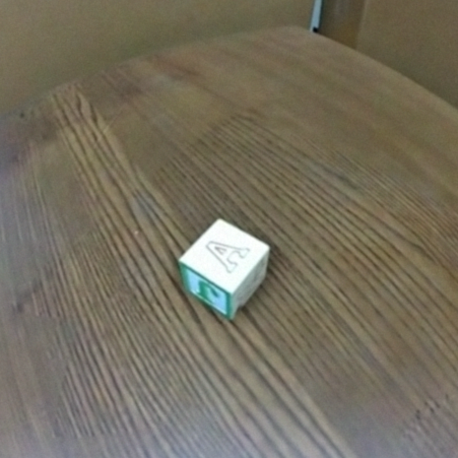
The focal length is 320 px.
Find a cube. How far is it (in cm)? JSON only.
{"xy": [232, 277], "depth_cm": 13.9}
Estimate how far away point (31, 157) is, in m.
0.234
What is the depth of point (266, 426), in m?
0.133
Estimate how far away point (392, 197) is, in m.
0.213
